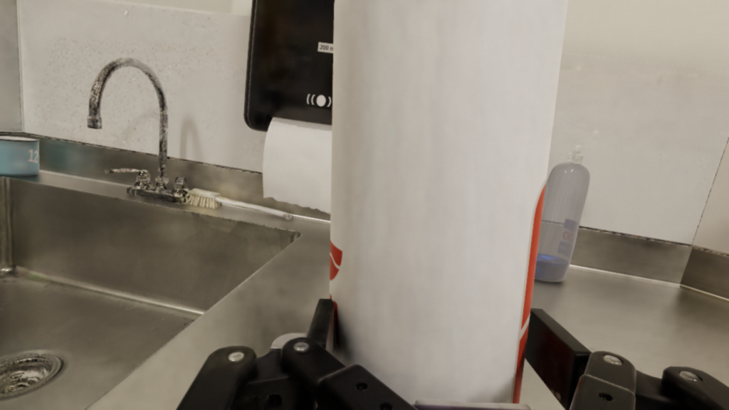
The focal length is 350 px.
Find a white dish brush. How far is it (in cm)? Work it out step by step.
Position in the image: (216, 198)
Edges: (190, 196), (283, 211)
Size in the image = sqrt((283 - 190)^2 + (211 - 196)^2) = 94 px
Actual size ≈ 23.0 cm
Depth = focal length * actual size / size in the image = 350 * 23.0 / 94 = 85.6 cm
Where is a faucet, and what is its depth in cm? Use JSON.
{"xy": [161, 185], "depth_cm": 85.6}
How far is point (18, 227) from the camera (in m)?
0.874
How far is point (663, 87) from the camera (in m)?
0.728
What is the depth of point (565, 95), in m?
0.756
